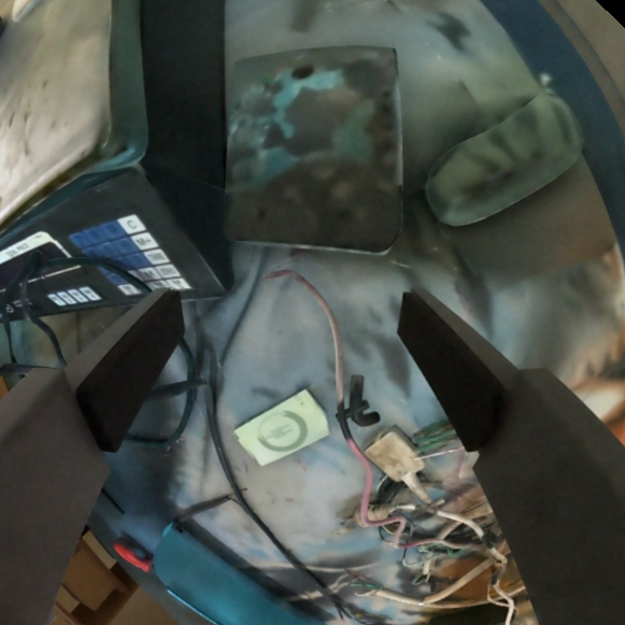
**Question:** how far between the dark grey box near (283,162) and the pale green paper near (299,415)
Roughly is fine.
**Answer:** Close to 0.15 m.

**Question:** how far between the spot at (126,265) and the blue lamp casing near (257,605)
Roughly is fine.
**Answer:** Close to 0.32 m.

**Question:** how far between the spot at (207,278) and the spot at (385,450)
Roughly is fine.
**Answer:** Close to 0.15 m.

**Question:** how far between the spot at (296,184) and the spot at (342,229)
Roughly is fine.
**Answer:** Close to 0.03 m.

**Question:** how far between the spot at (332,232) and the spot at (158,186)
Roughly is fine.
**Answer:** Close to 0.08 m.

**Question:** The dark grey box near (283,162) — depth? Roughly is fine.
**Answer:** 0.14 m, roughly.

